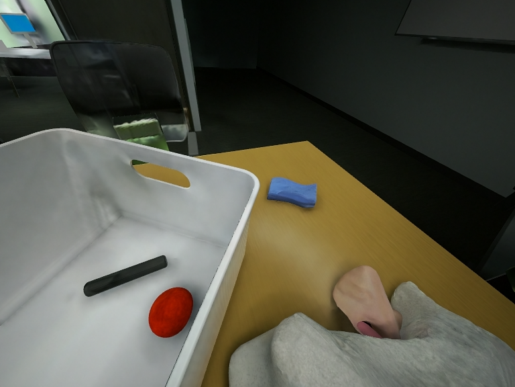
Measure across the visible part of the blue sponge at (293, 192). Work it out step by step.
Actual size ~ 10.3 cm
Edge pixels: (269, 188), (316, 196)
Size in pixels = sqrt((316 - 269)**2 + (196 - 188)**2) = 48 px
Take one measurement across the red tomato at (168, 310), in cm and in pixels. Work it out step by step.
Actual size ~ 4.6 cm
Edge pixels: (152, 303), (188, 320)
Size in pixels = sqrt((188 - 152)**2 + (320 - 303)**2) = 40 px
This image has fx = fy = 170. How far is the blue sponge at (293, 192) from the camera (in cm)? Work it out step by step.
Distance = focal length * actual size / size in pixels = 170 * 10.3 / 48 = 36.5 cm
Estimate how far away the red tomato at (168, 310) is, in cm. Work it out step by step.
Distance = focal length * actual size / size in pixels = 170 * 4.6 / 40 = 19.5 cm
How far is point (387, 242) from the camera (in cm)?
33.3
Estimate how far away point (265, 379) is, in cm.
16.2
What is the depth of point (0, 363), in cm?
18.0
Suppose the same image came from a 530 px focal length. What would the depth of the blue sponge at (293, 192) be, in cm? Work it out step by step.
Distance = focal length * actual size / size in pixels = 530 * 10.3 / 48 = 113.7 cm
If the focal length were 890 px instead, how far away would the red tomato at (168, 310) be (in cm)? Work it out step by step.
Distance = focal length * actual size / size in pixels = 890 * 4.6 / 40 = 102.3 cm
